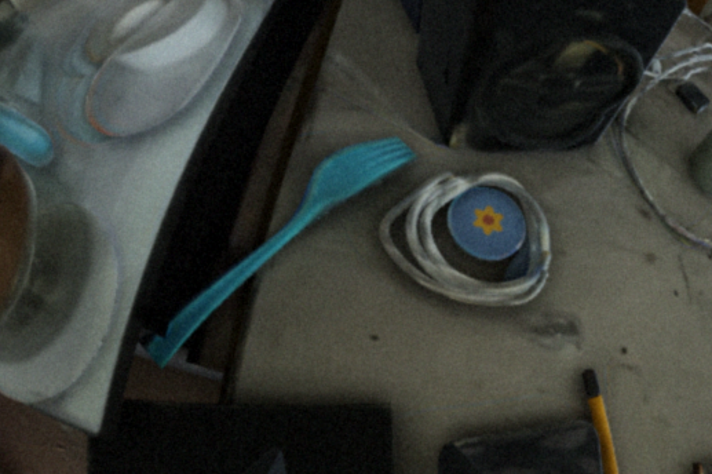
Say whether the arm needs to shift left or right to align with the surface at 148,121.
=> left
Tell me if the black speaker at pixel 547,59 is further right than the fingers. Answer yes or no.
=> yes
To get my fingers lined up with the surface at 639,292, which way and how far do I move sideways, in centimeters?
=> right by 16 cm
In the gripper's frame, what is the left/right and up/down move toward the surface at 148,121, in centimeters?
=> left by 10 cm, up by 10 cm
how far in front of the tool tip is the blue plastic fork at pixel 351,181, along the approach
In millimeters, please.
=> 135 mm
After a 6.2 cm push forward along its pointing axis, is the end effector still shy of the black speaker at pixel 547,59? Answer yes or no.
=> yes
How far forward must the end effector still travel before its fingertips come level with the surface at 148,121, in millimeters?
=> 96 mm
